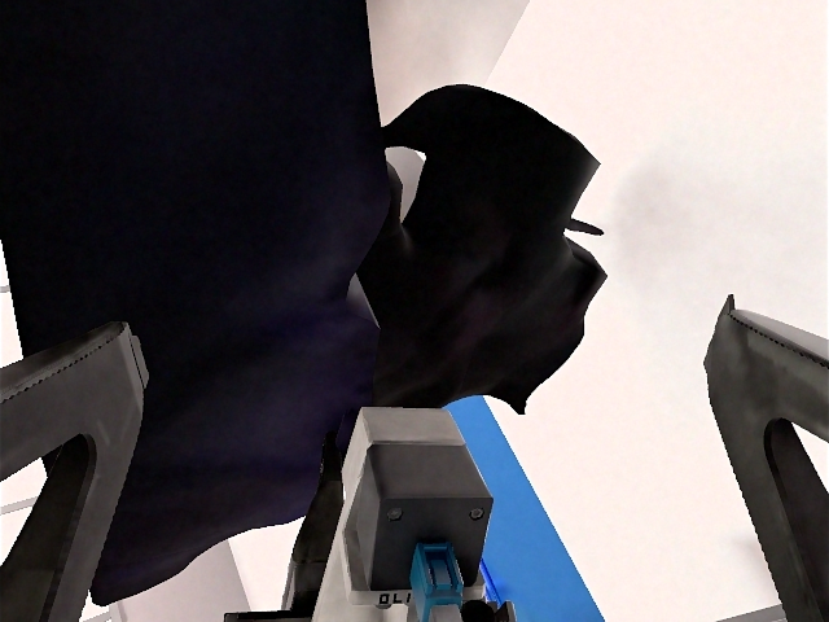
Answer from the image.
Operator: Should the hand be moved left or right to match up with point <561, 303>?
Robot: I'm going with right.
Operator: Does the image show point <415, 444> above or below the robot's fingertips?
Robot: Point <415, 444> appears below the robot's fingertips in the image.
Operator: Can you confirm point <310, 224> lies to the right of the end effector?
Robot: No
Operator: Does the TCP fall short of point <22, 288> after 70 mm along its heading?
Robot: Yes
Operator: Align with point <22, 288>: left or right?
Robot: Left.
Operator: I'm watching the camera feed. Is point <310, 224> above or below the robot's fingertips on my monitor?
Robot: Point <310, 224> appears above the robot's fingertips in the 2D image.
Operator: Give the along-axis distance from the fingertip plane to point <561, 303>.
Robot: Close to 320 mm.
